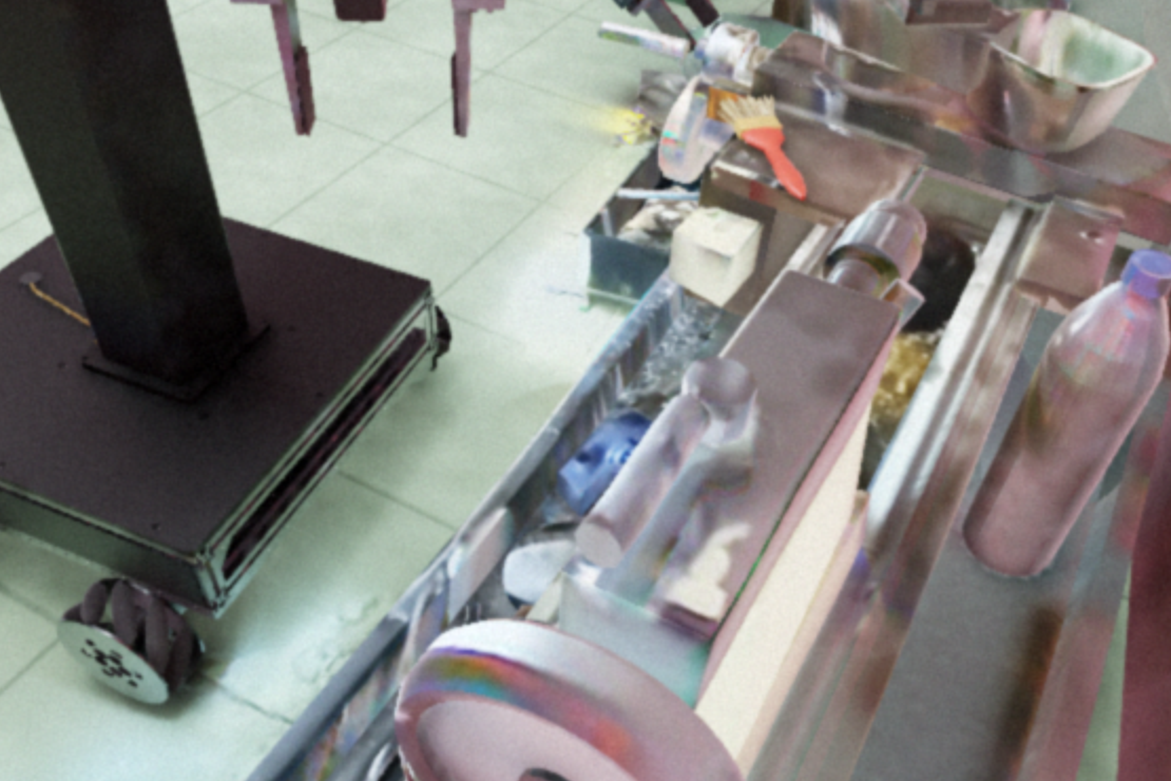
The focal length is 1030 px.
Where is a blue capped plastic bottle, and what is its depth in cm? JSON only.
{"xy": [1074, 435], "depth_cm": 72.9}
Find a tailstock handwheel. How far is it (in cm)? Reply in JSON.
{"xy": [488, 735], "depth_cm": 32.0}
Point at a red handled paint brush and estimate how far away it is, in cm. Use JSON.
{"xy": [760, 123], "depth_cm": 85.6}
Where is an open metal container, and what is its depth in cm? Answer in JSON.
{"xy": [1056, 110], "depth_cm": 78.0}
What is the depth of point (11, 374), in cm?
131.9
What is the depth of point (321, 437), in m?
1.442
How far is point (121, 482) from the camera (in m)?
1.208
